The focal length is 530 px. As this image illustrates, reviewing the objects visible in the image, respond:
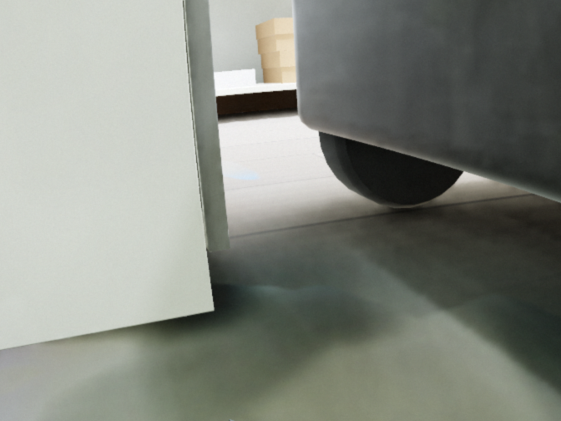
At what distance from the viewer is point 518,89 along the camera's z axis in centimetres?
21.1

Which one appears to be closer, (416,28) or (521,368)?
(521,368)

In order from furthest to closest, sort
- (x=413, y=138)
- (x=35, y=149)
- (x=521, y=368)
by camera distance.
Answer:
(x=413, y=138) > (x=35, y=149) > (x=521, y=368)

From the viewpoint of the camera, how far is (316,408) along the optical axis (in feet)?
0.71

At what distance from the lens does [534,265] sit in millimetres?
350

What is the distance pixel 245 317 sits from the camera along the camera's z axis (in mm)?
307

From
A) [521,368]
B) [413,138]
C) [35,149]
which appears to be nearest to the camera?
[521,368]

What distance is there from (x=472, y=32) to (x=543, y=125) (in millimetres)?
63

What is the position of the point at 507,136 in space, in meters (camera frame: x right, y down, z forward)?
(0.101, -0.035, 0.224)

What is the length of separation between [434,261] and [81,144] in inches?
9.82

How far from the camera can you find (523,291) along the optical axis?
0.31m

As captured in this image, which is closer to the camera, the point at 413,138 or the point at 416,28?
the point at 416,28

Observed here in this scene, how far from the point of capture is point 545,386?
0.21m

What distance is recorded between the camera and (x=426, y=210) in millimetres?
499

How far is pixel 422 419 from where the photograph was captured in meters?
0.20

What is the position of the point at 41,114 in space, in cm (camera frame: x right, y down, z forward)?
(-12.7, -5.3, 26.3)

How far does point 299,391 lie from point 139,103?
6.66 inches

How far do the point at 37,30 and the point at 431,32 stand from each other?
20.6 cm

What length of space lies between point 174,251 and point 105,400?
3.88 inches

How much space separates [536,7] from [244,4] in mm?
1734

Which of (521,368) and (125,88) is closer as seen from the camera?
(521,368)

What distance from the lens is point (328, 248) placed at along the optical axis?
16.25 inches

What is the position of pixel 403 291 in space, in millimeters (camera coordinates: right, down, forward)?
(77, 50, 324)
